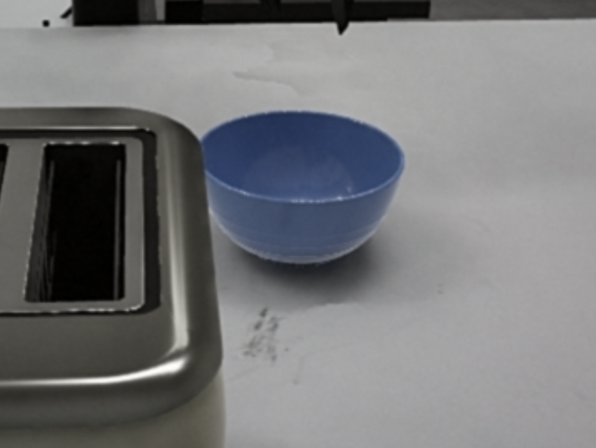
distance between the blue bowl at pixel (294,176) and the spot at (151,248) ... 0.408m
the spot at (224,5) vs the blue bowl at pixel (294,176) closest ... the blue bowl at pixel (294,176)
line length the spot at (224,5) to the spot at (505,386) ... 0.570m
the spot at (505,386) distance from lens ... 0.743m
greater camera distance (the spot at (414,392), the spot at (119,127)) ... the spot at (414,392)
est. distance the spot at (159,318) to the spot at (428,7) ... 0.824m
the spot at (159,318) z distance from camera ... 0.456m
